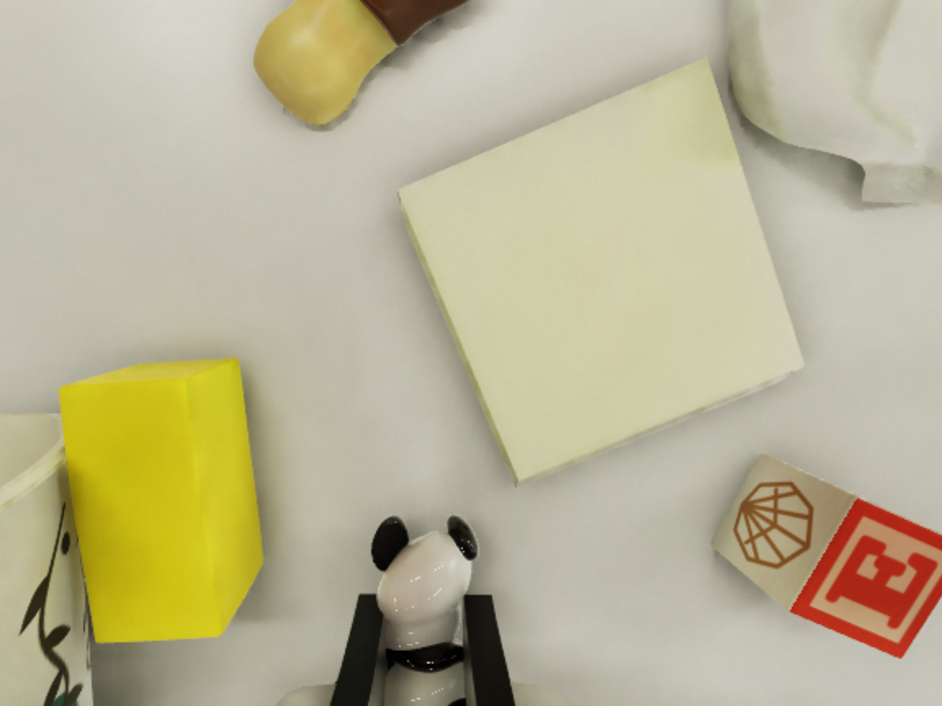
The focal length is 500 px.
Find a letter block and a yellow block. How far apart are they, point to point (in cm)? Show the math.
Letter block: pixel (890, 595), depth ≈ 11.1 cm
Yellow block: pixel (193, 446), depth ≈ 10.7 cm
Difference in the image plane ≈ 15.7 cm
Depth difference = 11.1 - 10.7 = 0.4 cm
Distance = √(difference in the image plane² + depth difference²) = √(15.7² + 0.4²) = 15.7 cm
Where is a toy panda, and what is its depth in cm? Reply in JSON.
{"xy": [444, 561], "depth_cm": 11.6}
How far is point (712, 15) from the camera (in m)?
0.12
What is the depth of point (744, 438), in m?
0.14
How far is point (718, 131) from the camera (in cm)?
11.6
